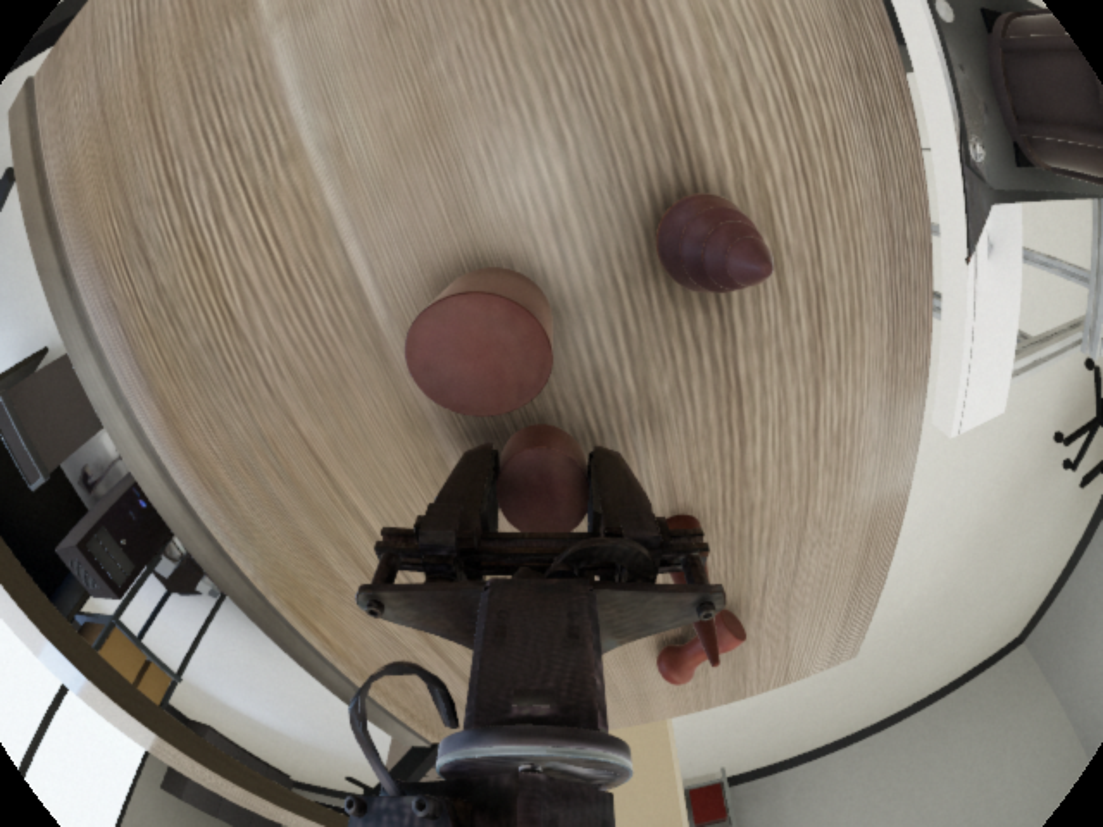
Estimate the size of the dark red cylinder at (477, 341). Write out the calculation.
Actual size ~ 4.0 cm
Edge pixels: (405, 341), (553, 341)
Size in the image = 553 - 405 = 148 px
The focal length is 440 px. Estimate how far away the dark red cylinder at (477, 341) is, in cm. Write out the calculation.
Depth = focal length * actual size / size in the image = 440 * 4.0 / 148 = 11.9 cm
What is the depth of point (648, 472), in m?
0.185
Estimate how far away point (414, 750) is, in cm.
34.2
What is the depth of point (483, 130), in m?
0.122
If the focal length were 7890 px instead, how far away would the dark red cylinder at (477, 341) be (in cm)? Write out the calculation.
Depth = focal length * actual size / size in the image = 7890 * 4.0 / 148 = 213.2 cm
